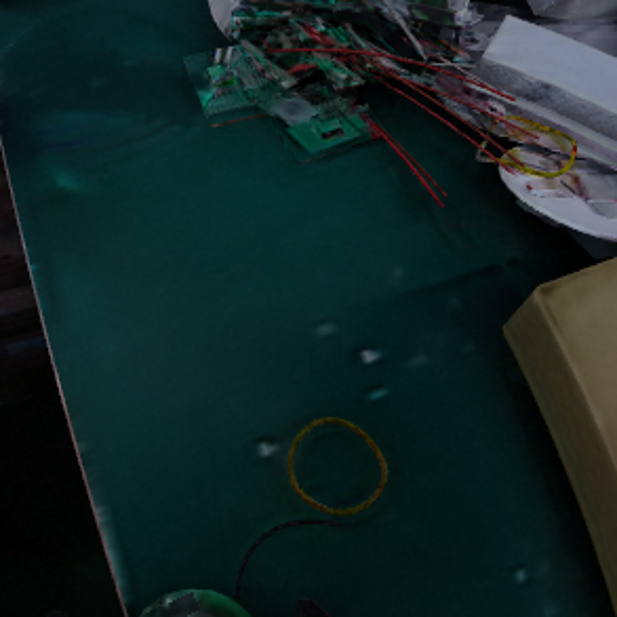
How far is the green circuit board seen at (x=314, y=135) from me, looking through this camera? About 16.6 centimeters from the camera.
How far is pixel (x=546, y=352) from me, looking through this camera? About 11.3 centimeters from the camera.
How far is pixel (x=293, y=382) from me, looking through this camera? About 13.4 centimeters from the camera.
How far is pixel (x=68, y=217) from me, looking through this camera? About 14.9 centimeters from the camera.
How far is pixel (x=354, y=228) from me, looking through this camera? About 15.5 centimeters from the camera.
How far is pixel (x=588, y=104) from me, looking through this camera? About 15.1 centimeters from the camera.
